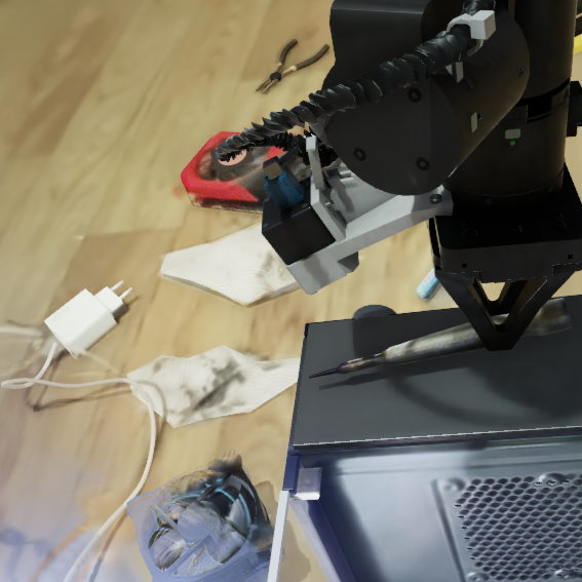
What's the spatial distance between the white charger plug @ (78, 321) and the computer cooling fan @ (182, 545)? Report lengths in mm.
325 millimeters
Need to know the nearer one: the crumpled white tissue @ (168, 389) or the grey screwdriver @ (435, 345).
the grey screwdriver
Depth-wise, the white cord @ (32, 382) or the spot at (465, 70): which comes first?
the spot at (465, 70)
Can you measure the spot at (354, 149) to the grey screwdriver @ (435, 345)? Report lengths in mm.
182 millimeters
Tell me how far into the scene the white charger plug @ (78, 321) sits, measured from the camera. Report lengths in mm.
923 millimeters
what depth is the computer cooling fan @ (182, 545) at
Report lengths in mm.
672 millimeters
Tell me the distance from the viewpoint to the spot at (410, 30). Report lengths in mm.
295 millimeters
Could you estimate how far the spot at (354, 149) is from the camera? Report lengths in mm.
339 millimeters
